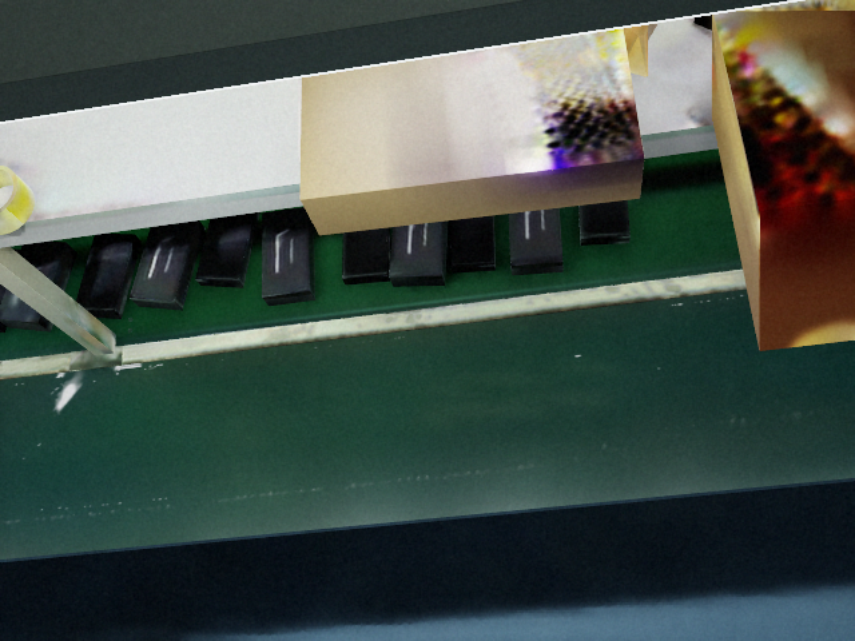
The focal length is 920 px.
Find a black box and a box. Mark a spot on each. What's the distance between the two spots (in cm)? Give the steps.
Black box: pixel (163, 271), depth ≈ 171.2 cm
Box: pixel (218, 262), depth ≈ 171.6 cm
Difference in the image plane ≈ 10.2 cm
Depth difference = 171.6 − 171.2 = 0.4 cm
Straight-line distance = √(difference in the image plane² + depth difference²) = √(10.2² + 0.4²) = 10.2 cm
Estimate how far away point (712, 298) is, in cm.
156.7
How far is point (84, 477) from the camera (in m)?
1.614
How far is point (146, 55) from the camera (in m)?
0.542
